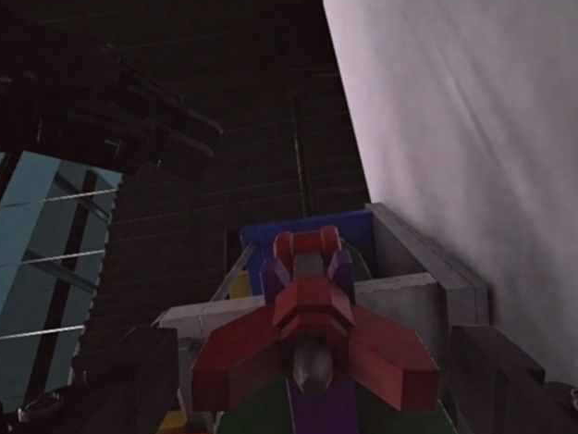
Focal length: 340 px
**Depth reading at the wing nut located at (405, 381) in centimetres? Digits only.**
6.3

**How far off is the spot at (395, 103) from whoever took this picture in centimetres? Digits only.**
23.3

**hey which is further back, the spot at (457, 394) or the spot at (332, 245)**
spot at (332, 245)

**Can you tell how far the spot at (460, 135) is from the camera in centimetres? Digits only.**
13.7

**Which is nearer to us in this shot, the spot at (21, 132) or the spot at (451, 371)?**
spot at (451, 371)

